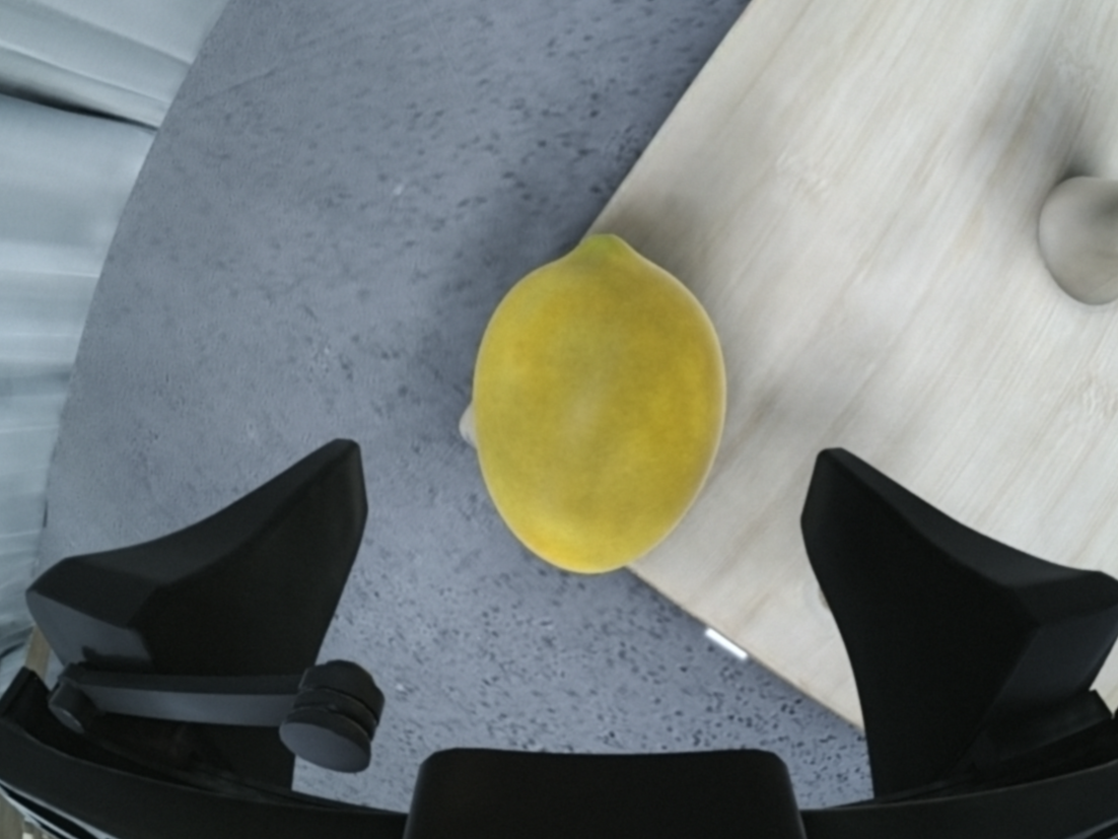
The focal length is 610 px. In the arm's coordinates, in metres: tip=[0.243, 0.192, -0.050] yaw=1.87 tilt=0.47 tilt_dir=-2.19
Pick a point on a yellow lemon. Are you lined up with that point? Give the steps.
Yellow lemon: pixel (642, 387)
Going straight down, the gripper lands at: (593, 479)
Error right in the picture ≈ 0.010 m
Error up in the picture ≈ 0.020 m
Picture right, in the arm's axes = (cos(yaw), sin(yaw)) = (cos(1.87), sin(1.87)) = (-0.295, 0.956)
Picture up, in the arm's axes = (-sin(yaw), cos(yaw)) = (-0.956, -0.295)
Move = error right · picture right + error up · picture up = 0.010 · (-0.295, 0.956) + 0.020 · (-0.956, -0.295) = (-0.022, 0.004) m
Target = tip + move = (0.243, 0.192) + (-0.022, 0.004) = (0.221, 0.196) m
Distance to move = √((-0.022)² + 0.004²) = 0.022 m
Lined up (within 0.02 m)? 0.022 ≥ 0.02, so no
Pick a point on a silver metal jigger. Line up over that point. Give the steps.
Silver metal jigger: pixel (1101, 262)
Going straight down, the gripper lands at: (593, 479)
Error right in the picture ≈ 0.135 m
Error up in the picture ≈ 0.055 m
Picture right, in the arm's axes = (cos(yaw), sin(yaw)) = (cos(1.87), sin(1.87)) = (-0.295, 0.956)
Picture up, in the arm's axes = (-sin(yaw), cos(yaw)) = (-0.956, -0.295)
Move = error right · picture right + error up · picture up = 0.135 · (-0.295, 0.956) + 0.055 · (-0.956, -0.295) = (-0.092, 0.113) m
Target = tip + move = (0.243, 0.192) + (-0.092, 0.113) = (0.151, 0.305) m
Distance to move = √((-0.092)² + 0.113²) = 0.146 m
Already lined up (within 0.02 m)? 0.146 ≥ 0.02, so no
